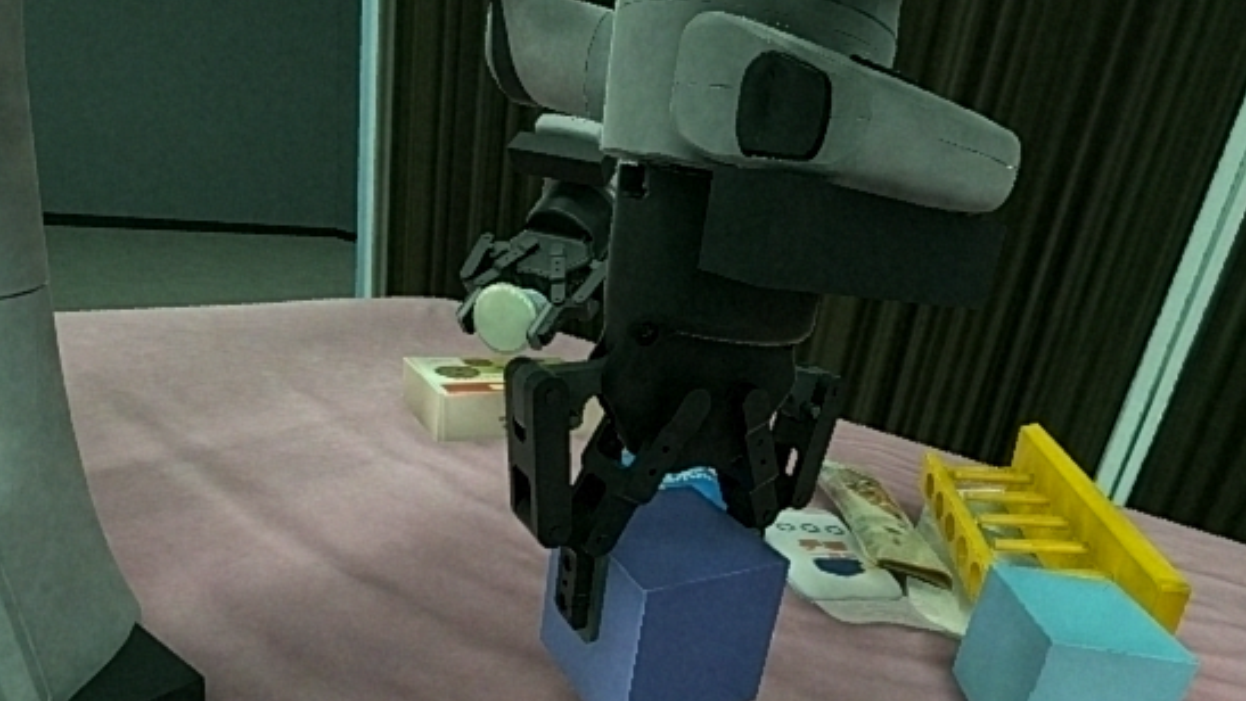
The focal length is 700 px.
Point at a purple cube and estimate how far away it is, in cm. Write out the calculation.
Position in the image: (679, 672)
Endpoints: (565, 674), (780, 553)
Apparent size = √((780 - 565)² + (674 - 553)²) = 247 px
Physical size ≈ 9.9 cm
Depth = focal length × physical size / apparent size = 700 × 9.9 / 247 = 28.1 cm
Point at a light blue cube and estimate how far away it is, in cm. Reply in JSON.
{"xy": [1076, 647], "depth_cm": 30.7}
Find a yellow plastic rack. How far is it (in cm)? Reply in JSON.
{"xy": [1099, 547], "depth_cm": 44.2}
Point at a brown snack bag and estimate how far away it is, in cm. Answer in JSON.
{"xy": [862, 504], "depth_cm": 52.9}
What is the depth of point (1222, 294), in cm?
101.7
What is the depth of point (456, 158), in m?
1.466
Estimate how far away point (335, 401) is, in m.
0.599
